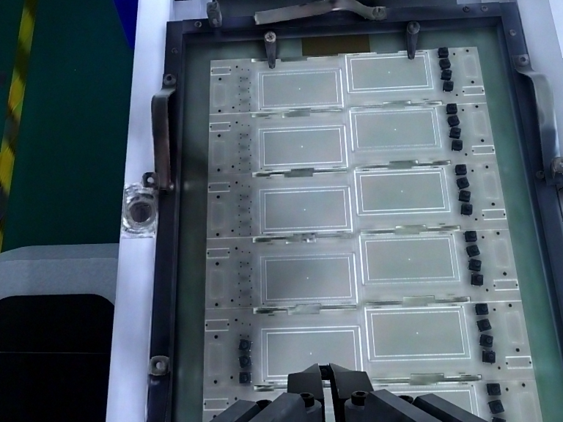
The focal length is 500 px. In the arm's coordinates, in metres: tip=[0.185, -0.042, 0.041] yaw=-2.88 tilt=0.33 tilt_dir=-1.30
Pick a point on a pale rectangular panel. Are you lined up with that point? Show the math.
Pale rectangular panel: at (451, 341)
Spot straight below the gripper: (319, 369)
Offset right in the picture ≈ 0.077 m
Offset up in the picture ≈ 0.014 m
Picture right, in the arm's axes = (cos(yaw), sin(yaw)) = (cos(-2.88), sin(-2.88)) = (-0.966, -0.259)
Picture up, in the arm's axes = (-sin(yaw), cos(yaw)) = (0.259, -0.966)
Move = offset right × picture right + offset up × picture up = 0.077 × (-0.966, -0.259) + 0.014 × (0.259, -0.966) = (-0.071, -0.033) m
Goal = tip + move = (0.185, -0.042) + (-0.071, -0.033) = (0.114, -0.075) m
Length of the move = √((-0.071)² + (-0.033)²) = 0.078 m
Lined up (within 0.02 m)? 0.078 ≥ 0.02, so no
